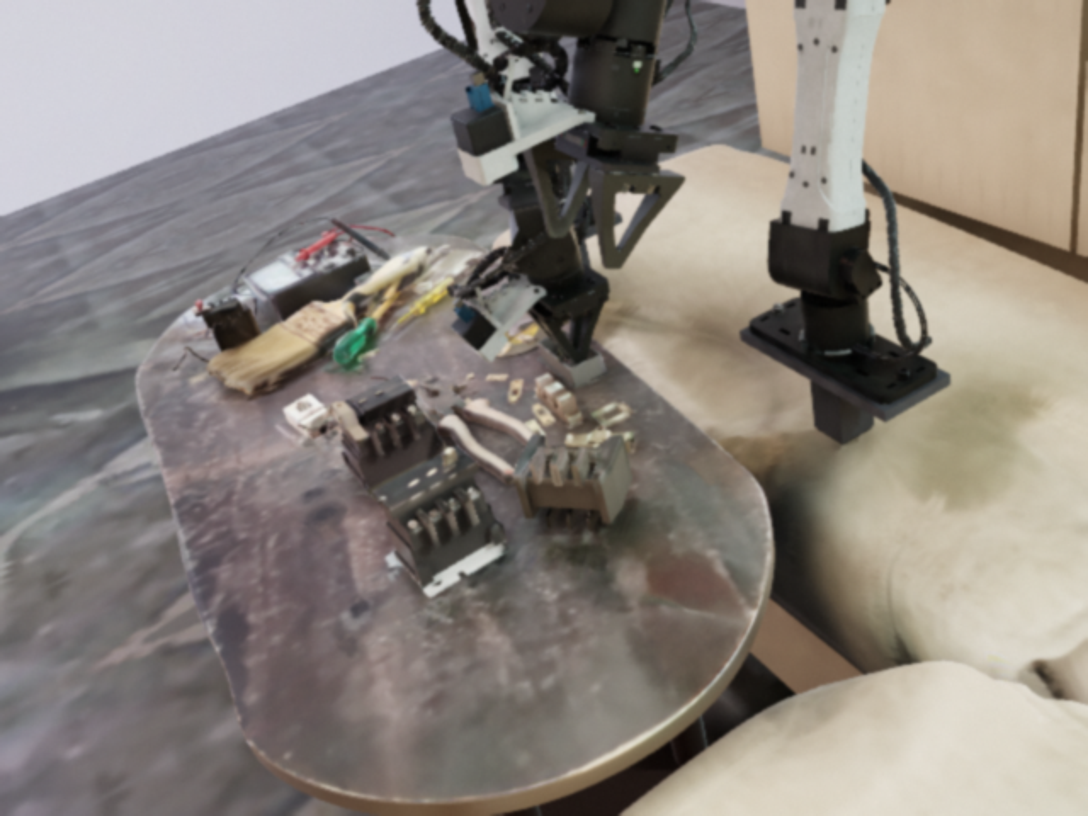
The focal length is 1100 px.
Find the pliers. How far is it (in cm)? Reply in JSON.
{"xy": [454, 429], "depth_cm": 109.8}
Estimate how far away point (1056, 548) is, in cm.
93.9
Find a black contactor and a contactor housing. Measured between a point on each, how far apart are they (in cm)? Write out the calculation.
Black contactor: pixel (447, 536), depth ~ 92.3 cm
Contactor housing: pixel (543, 485), depth ~ 94.1 cm
Offset across the image ~ 9.0 cm
Depth offset = 94.1 - 92.3 = 1.8 cm
Straight-line distance = sqrt(offset across the image**2 + depth offset**2) = sqrt(9.0**2 + 1.8**2) = 9.2 cm
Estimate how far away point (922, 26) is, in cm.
139.5
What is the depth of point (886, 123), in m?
1.529
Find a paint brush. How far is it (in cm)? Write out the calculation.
Location: (279, 349)
Edge pixels: (222, 382), (424, 269)
Apparent size = sqrt((424 - 222)**2 + (382 - 269)**2) = 231 px
Physical size ~ 29.2 cm
Distance = focal length * physical size / apparent size = 1100 * 29.2 / 231 = 139.0 cm
